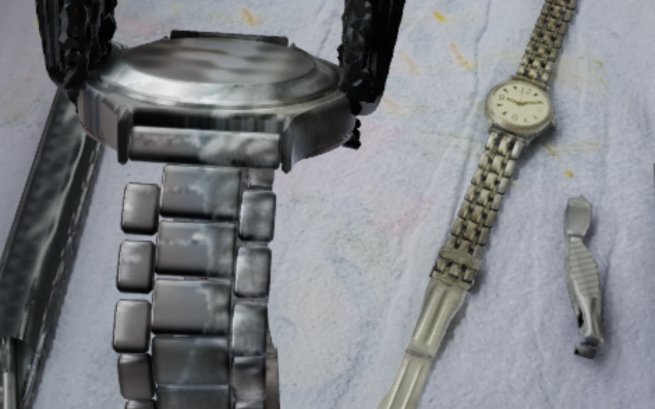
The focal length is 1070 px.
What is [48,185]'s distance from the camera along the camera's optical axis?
1.239 ft

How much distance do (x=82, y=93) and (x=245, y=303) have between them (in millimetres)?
36

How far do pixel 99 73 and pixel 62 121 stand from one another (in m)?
0.272

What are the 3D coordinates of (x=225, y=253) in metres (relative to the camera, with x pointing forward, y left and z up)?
(0.117, 0.011, -0.005)

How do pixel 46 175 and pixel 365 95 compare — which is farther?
pixel 46 175

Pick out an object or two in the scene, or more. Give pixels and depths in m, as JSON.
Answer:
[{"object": "silver wristwatch", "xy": [202, 137], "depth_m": 0.121}, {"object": "small gold tone wristwatch", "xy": [531, 117], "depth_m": 0.417}]

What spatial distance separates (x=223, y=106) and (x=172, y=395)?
0.111 ft

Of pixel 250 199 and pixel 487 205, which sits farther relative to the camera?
pixel 487 205

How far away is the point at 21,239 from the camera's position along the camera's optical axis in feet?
1.191

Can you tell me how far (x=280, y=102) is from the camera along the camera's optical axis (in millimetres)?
128

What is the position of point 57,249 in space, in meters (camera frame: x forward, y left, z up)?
(0.364, 0.092, -0.015)

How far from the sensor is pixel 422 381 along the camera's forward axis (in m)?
0.353

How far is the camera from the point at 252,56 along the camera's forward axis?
14.2 centimetres

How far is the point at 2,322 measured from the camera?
1.127ft

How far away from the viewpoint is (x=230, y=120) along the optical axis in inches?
4.89

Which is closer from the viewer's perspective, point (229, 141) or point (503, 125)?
point (229, 141)

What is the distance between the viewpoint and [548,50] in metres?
0.448
